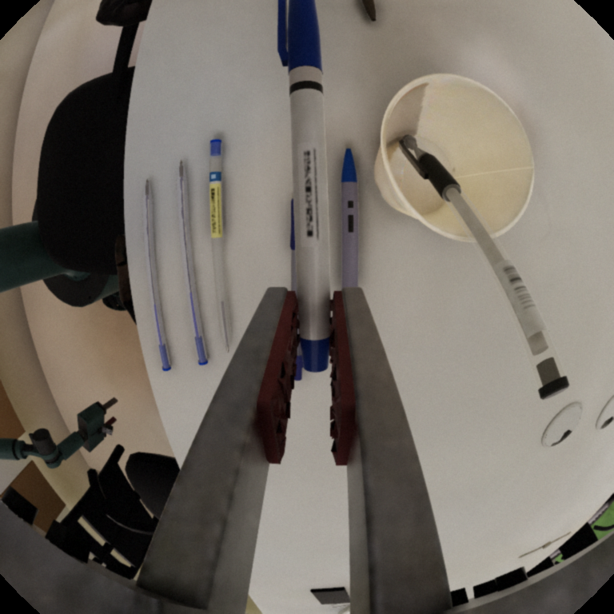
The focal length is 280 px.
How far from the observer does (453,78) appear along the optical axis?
0.073m

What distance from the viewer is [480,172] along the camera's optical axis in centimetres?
11.6

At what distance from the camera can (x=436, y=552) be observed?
0.055ft

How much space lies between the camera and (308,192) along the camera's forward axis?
2.47 inches

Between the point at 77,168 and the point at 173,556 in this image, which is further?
the point at 77,168

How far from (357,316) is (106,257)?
1.925 ft

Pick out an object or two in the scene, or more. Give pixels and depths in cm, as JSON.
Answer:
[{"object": "clear ballpoint pen", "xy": [181, 189], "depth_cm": 15.3}, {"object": "light grey marker pen", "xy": [312, 310], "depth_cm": 7.1}, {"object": "clear gel pen", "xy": [536, 349], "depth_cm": 5.6}, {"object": "black rectangular slab", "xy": [332, 595], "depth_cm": 37.5}, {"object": "oval disc", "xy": [552, 436], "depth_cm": 20.8}]

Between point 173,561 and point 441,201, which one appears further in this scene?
point 441,201

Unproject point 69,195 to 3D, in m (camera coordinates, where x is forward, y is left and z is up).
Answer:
(0.418, 0.512, 0.241)

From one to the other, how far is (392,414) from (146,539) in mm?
1227

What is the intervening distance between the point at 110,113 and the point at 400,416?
2.145 ft

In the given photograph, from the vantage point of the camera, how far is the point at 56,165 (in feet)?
1.296

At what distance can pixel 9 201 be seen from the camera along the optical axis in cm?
87.2

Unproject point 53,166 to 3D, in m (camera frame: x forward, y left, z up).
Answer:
(0.396, 0.579, 0.321)

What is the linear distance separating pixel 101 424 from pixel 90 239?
0.540 metres

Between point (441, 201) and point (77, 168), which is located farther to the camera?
point (77, 168)

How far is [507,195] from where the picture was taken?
0.320 feet

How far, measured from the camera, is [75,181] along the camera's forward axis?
1.341 feet
